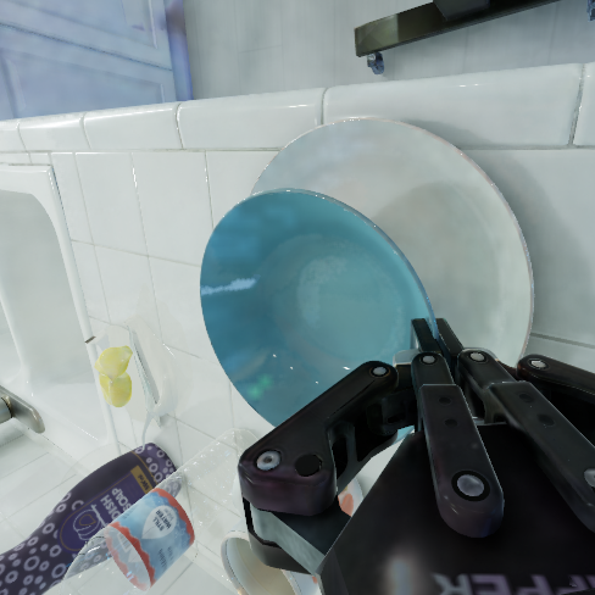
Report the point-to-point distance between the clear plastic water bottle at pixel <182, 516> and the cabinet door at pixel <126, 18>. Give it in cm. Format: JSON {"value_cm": 156.4}
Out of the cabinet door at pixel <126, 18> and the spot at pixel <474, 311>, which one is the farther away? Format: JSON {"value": "cabinet door at pixel <126, 18>"}
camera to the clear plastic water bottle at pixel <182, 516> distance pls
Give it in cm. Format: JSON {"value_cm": 33.4}
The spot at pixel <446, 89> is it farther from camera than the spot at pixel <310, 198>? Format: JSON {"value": true}
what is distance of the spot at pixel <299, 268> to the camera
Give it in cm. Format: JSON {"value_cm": 22.3}
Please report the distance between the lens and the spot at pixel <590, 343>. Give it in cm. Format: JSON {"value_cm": 18.1}
